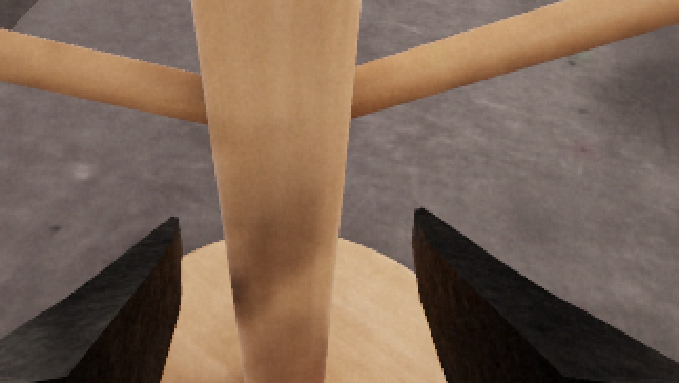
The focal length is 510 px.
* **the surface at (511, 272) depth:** 10 cm
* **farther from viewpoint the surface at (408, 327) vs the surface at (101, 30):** The surface at (101, 30)
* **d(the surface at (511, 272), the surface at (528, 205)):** 19 cm
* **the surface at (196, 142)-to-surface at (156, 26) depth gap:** 9 cm
